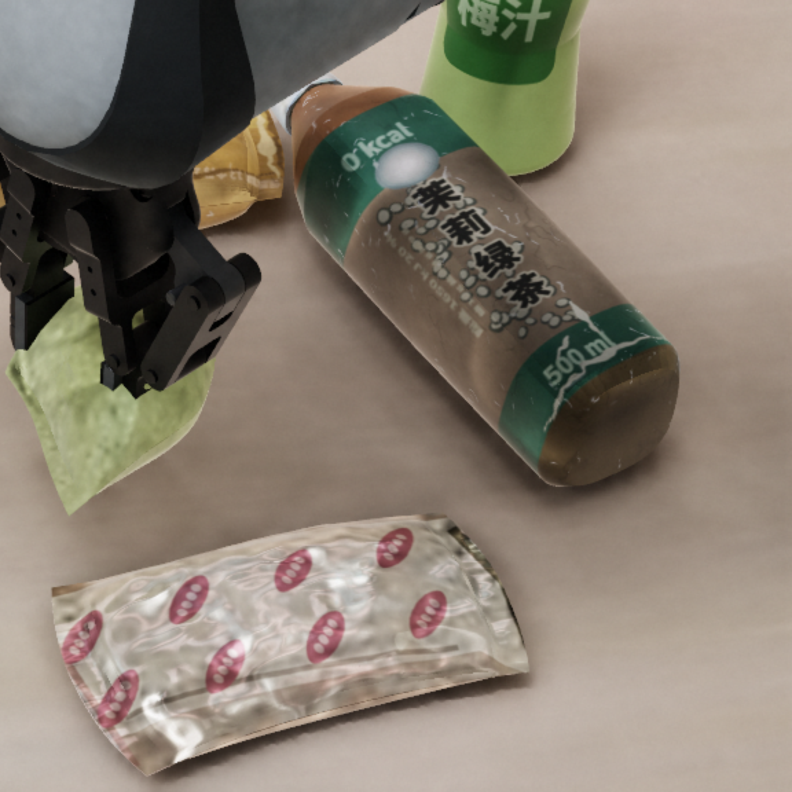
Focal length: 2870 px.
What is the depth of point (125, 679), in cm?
97.4
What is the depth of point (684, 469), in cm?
108.2
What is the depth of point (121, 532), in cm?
104.4
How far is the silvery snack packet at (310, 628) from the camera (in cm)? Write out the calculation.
Physical size ≈ 15.7 cm
Edges: (75, 687), (500, 581)
Apparent size = √((500 − 75)² + (687 − 581)²) = 438 px
Depth = focal length × physical size / apparent size = 2870 × 15.7 / 438 = 102.9 cm
